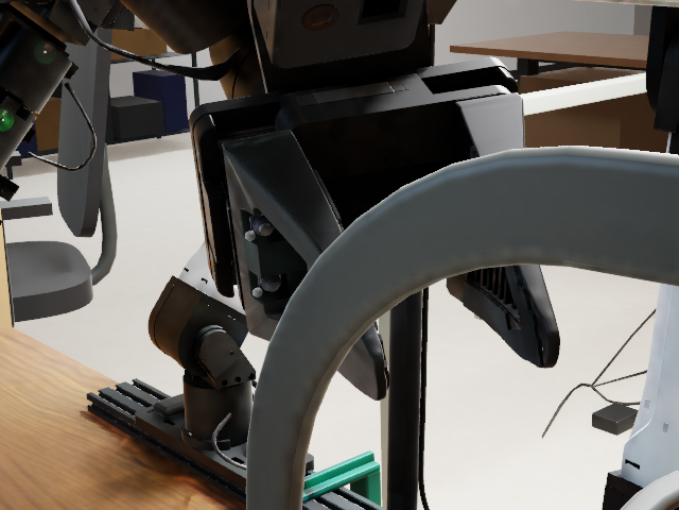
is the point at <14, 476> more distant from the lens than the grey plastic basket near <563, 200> yes
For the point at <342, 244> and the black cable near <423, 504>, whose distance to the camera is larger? the black cable near <423, 504>
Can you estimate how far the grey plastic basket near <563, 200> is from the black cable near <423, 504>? roughly 28.3 inches
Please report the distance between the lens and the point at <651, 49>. roughly 24.4 inches
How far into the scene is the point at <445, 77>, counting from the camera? roughly 14.0 inches
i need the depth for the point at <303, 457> roughly 8.8 inches
